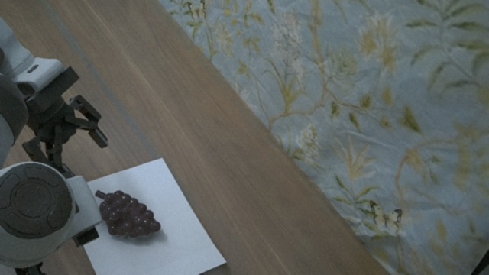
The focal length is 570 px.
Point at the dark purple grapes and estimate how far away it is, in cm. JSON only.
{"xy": [118, 221], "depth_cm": 104.5}
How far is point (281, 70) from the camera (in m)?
1.19
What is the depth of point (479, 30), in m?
0.77
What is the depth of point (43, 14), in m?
1.43
